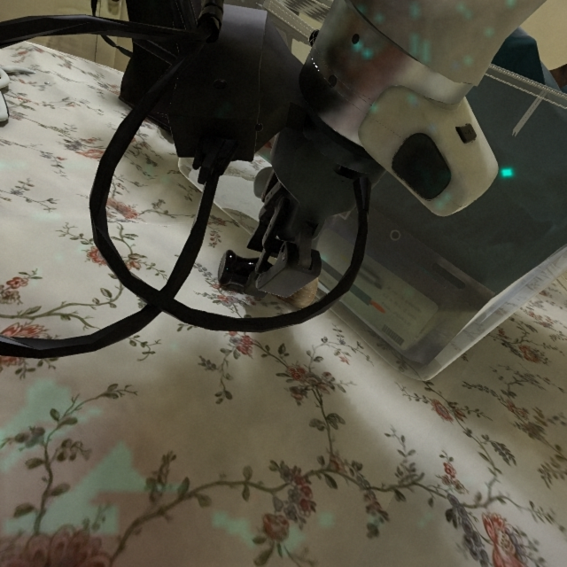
The surface at x=438, y=43 sits 154 mm from the camera.
The surface at x=180, y=19 sits 607 mm from the camera.
The surface at x=400, y=523 sits 216 mm from the camera.
